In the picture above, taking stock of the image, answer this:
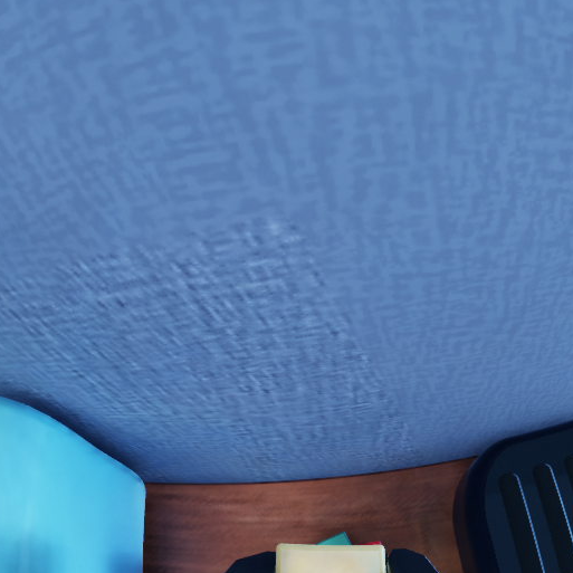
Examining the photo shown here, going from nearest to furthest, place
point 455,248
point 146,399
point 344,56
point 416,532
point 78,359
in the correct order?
point 344,56 < point 455,248 < point 78,359 < point 146,399 < point 416,532

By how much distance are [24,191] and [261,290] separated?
0.07m

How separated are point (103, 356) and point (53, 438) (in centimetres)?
6.1

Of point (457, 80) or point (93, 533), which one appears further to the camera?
point (93, 533)

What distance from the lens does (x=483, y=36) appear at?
0.06 meters

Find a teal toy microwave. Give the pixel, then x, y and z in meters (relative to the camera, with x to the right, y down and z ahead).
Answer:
(66, 557), at (-0.102, 0.116, 0.128)

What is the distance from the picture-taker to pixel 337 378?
0.15 m

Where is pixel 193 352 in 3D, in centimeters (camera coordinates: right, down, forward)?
(-3.2, 2.2, 13.4)

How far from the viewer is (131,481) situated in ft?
0.67

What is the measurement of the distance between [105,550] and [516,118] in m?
0.24

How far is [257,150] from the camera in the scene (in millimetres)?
79

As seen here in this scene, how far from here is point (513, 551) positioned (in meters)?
0.15

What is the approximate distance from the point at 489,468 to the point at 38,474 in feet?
0.77

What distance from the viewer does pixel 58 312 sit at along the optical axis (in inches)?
4.62

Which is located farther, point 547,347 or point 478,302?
point 547,347

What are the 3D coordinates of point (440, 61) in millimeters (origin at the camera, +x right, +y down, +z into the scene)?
(28, -44, 63)

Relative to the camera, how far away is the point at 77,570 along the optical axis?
0.13m

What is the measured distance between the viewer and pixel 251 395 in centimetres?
15.8
